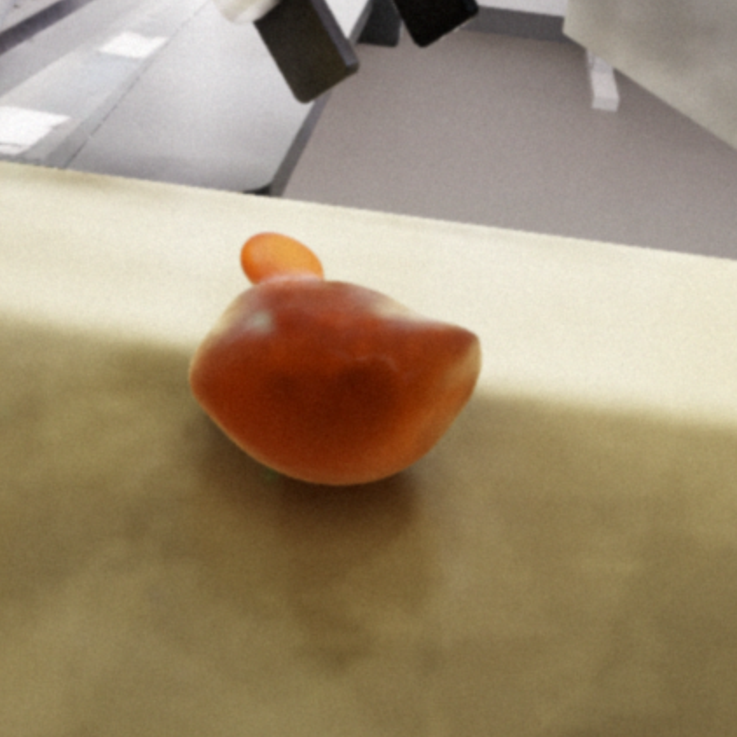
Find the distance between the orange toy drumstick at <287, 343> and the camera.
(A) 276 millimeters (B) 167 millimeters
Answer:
B
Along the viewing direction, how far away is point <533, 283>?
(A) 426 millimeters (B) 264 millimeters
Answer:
B
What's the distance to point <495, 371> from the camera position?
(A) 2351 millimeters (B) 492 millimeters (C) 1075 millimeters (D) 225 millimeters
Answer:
D
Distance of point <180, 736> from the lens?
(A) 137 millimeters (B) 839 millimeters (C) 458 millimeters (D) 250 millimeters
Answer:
A
